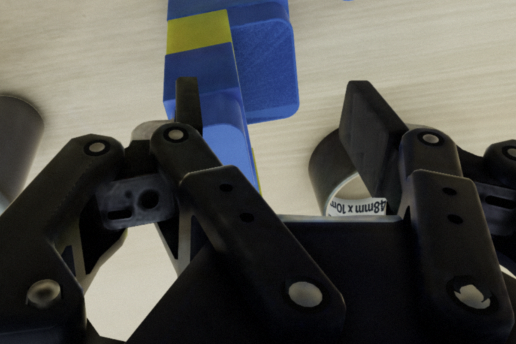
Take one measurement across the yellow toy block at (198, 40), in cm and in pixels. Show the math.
Real span ≈ 3.1 cm
Opposite edges: (166, 46), (231, 35)
Span in the image = sqrt((231 - 166)^2 + (46 - 35)^2) = 66 px
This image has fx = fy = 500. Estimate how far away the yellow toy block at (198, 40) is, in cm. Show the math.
Depth = focal length * real span / span in the image = 500 * 3.1 / 66 = 23.5 cm
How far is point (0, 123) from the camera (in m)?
0.324
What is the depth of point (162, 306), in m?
0.079
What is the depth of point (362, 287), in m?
0.083
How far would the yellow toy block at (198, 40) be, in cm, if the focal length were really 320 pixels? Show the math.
Depth = focal length * real span / span in the image = 320 * 3.1 / 66 = 15.0 cm
